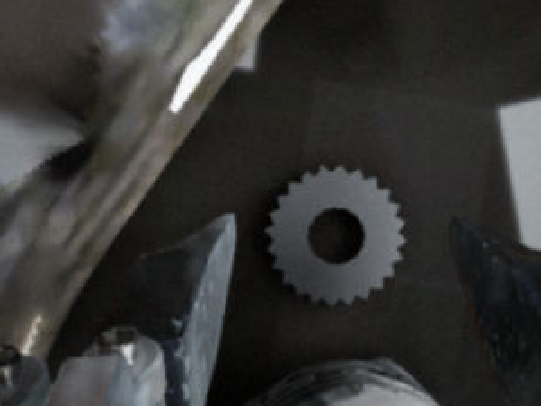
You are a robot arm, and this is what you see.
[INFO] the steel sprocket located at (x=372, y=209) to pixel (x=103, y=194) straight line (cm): 7.2
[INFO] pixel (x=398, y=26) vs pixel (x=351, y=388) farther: pixel (x=398, y=26)
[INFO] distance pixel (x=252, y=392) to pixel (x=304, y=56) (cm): 9.9
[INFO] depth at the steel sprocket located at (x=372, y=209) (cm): 16.4
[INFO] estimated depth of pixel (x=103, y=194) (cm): 15.4
